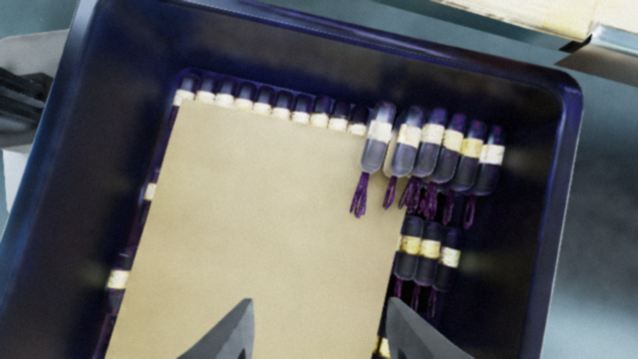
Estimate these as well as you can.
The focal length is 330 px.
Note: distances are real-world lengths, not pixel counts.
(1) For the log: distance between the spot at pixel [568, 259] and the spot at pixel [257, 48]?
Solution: 109.9 centimeters or so.
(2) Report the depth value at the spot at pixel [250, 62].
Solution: Looks like 40.8 centimeters.
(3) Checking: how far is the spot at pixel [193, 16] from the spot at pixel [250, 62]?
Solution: About 9.3 centimeters.
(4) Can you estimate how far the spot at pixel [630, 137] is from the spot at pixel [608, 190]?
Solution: My estimate is 18.6 centimeters.
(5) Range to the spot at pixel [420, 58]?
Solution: It's 30.8 centimeters away.
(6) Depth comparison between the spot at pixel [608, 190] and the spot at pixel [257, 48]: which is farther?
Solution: The spot at pixel [608, 190] is deeper.
